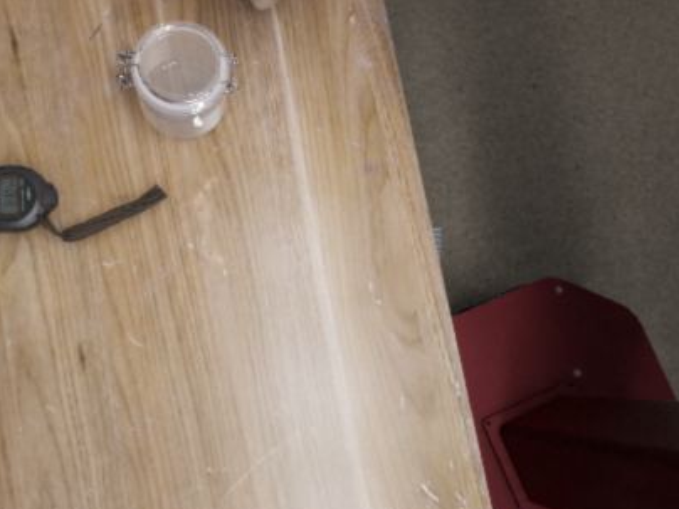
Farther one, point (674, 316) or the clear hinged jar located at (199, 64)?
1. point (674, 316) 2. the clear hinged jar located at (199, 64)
1. point (674, 316)

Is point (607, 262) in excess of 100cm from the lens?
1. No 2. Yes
2. Yes

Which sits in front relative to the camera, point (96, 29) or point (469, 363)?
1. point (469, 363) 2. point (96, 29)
2. point (96, 29)

